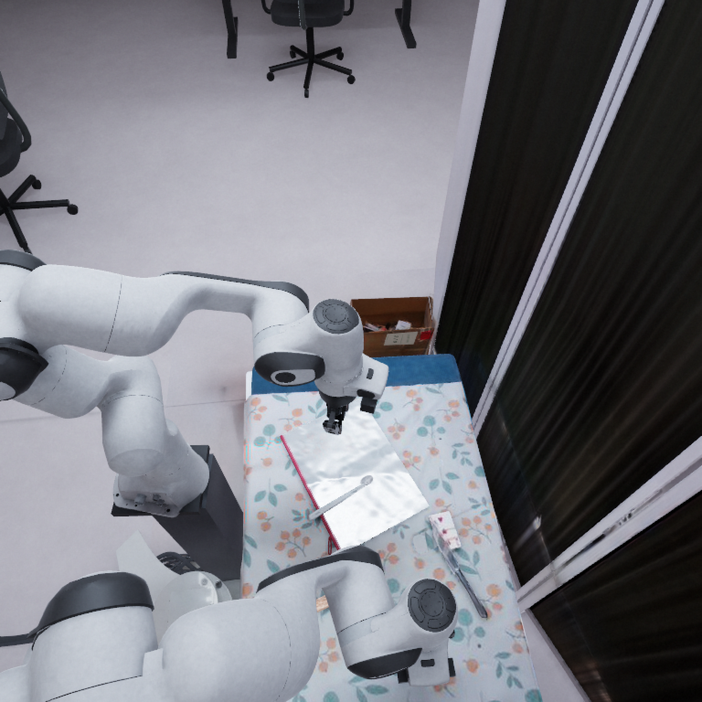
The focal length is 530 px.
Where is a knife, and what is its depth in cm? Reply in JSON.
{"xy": [435, 531], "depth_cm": 120.0}
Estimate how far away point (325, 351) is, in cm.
80.9
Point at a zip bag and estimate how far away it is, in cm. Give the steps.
Pixel: (390, 495)
Edges: (324, 414), (380, 533)
Apparent size = sqrt((380 - 324)^2 + (533 - 414)^2) = 132 px
Physical size: about 33.3 cm
Depth = focal length * physical size / apparent size = 530 * 33.3 / 132 = 133.7 cm
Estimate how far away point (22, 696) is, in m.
0.501
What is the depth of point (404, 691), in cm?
103.3
